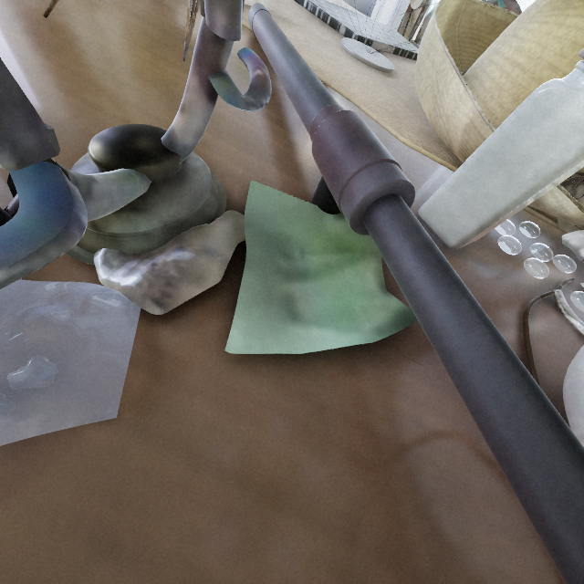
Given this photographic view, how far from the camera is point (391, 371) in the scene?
0.106m

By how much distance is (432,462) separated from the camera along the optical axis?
9.2 cm

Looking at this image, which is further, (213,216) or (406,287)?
(213,216)

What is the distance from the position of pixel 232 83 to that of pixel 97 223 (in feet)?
0.222

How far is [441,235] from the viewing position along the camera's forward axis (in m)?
0.172

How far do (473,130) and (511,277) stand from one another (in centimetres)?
12.8

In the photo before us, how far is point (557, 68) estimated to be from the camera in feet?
0.625

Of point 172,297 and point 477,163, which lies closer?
point 172,297

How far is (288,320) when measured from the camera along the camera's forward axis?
0.314 ft

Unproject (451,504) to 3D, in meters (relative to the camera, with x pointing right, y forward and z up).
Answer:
(0.059, 0.086, -0.079)

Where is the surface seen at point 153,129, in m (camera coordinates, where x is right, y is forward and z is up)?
(-0.056, 0.093, 0.066)

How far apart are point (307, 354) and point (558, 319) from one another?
0.668 feet

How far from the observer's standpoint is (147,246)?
0.095 metres

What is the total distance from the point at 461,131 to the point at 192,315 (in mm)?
268

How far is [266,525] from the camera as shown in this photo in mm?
68

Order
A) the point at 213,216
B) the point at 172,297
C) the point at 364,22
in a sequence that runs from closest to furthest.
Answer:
the point at 172,297 → the point at 213,216 → the point at 364,22

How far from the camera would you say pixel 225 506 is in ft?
0.221
